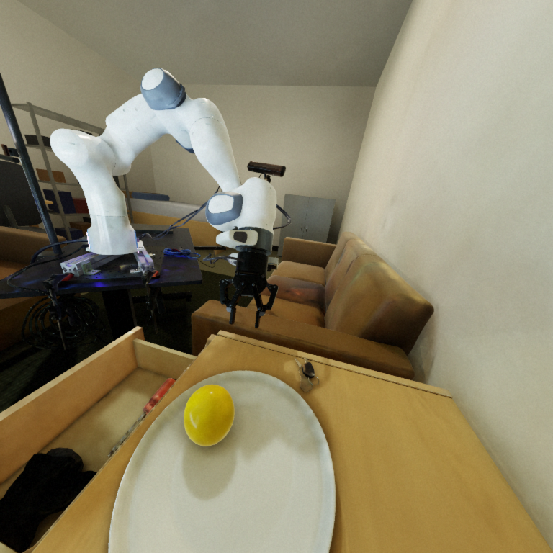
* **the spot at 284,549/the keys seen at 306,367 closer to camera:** The spot at 284,549
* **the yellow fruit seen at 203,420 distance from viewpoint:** 9.9 in
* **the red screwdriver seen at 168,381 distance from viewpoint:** 20.5 in
